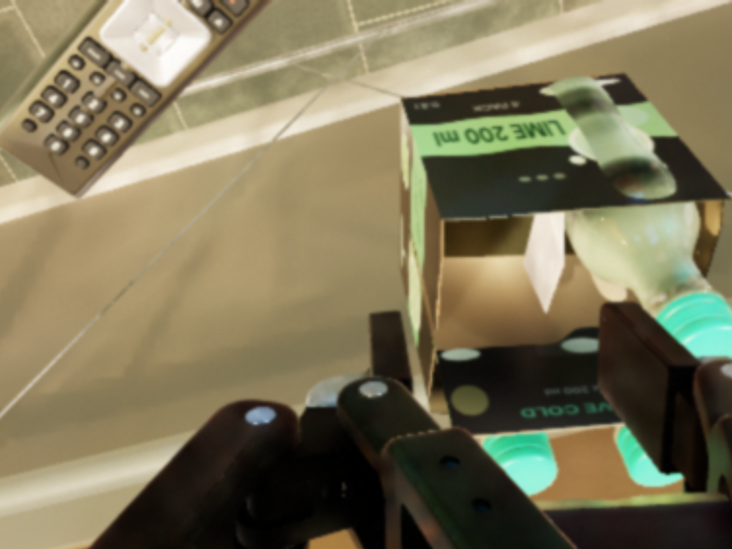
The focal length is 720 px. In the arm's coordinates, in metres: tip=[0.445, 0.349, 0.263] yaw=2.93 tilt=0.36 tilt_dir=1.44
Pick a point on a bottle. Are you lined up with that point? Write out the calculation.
Bottle: at (658, 232)
Spot straight below the gripper: (403, 18)
Offset right in the picture ≈ 0.081 m
Offset up in the picture ≈ -0.038 m
Picture right, in the arm's axes = (cos(yaw), sin(yaw)) = (cos(2.93), sin(2.93)) = (-0.978, 0.210)
Picture up, in the arm's axes = (-sin(yaw), cos(yaw)) = (-0.210, -0.978)
Move = offset right × picture right + offset up × picture up = 0.081 × (-0.978, 0.210) + (-0.038) × (-0.210, -0.978) = (-0.071, 0.054) m
Goal = tip + move = (0.445, 0.349) + (-0.071, 0.054) = (0.374, 0.403) m
Length of the move = √((-0.071)² + 0.054²) = 0.089 m
Lined up (within 0.02 m)? 0.089 ≥ 0.02, so no
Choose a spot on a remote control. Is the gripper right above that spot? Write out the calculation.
Remote control: at (154, 47)
Spot straight below the gripper: (403, 18)
Offset right in the picture ≈ -0.105 m
Offset up in the picture ≈ 0.004 m
Picture right, in the arm's axes = (cos(yaw), sin(yaw)) = (cos(2.93), sin(2.93)) = (-0.978, 0.210)
Picture up, in the arm's axes = (-sin(yaw), cos(yaw)) = (-0.210, -0.978)
Move = offset right × picture right + offset up × picture up = -0.105 × (-0.978, 0.210) + 0.004 × (-0.210, -0.978) = (0.102, -0.026) m
Goal = tip + move = (0.445, 0.349) + (0.102, -0.026) = (0.547, 0.323) m
Length of the move = √(0.102² + (-0.026)²) = 0.105 m
Lined up (within 0.02 m)? 0.105 ≥ 0.02, so no
